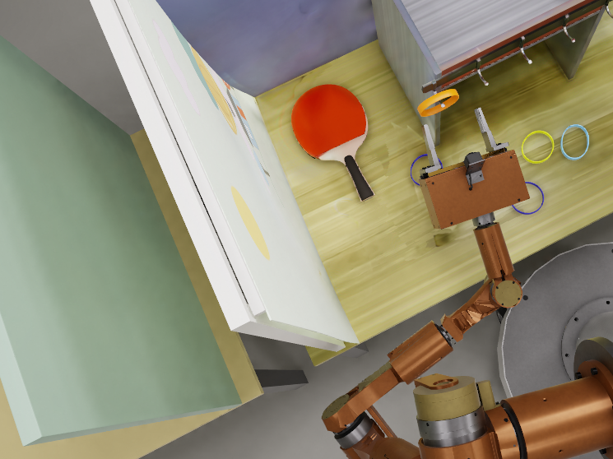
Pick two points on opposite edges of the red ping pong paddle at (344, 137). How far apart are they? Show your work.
Real size ≈ 12.6 cm
Opposite edges: (323, 160), (366, 116)
Size in pixels = √((366 − 323)² + (160 − 116)²) = 62 px
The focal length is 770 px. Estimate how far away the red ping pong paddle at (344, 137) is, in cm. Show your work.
Distance = focal length × real size ÷ size in pixels = 770 × 12.6 ÷ 62 = 156.5 cm
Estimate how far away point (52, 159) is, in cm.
109.8
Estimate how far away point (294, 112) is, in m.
1.605
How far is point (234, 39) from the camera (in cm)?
131.5
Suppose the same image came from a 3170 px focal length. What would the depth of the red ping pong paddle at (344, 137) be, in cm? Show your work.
Distance = focal length × real size ÷ size in pixels = 3170 × 12.6 ÷ 62 = 644.2 cm
